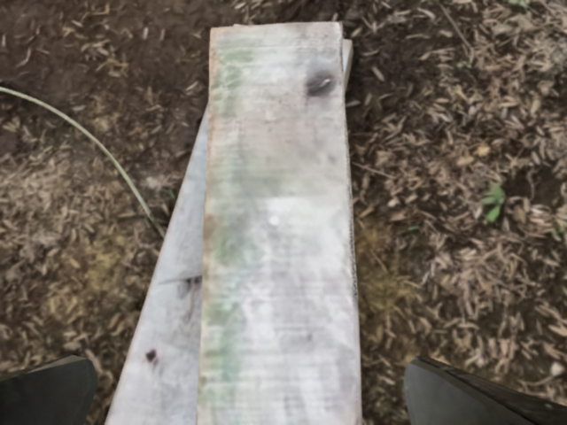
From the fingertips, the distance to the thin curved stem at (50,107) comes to 23.6 centimeters.
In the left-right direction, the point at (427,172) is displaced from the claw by 9.2 centimeters to the right.
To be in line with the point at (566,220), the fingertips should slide 16.1 centimeters to the right.
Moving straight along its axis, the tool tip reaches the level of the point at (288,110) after 11.2 centimeters.
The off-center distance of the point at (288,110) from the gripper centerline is 1.2 centimeters to the right.
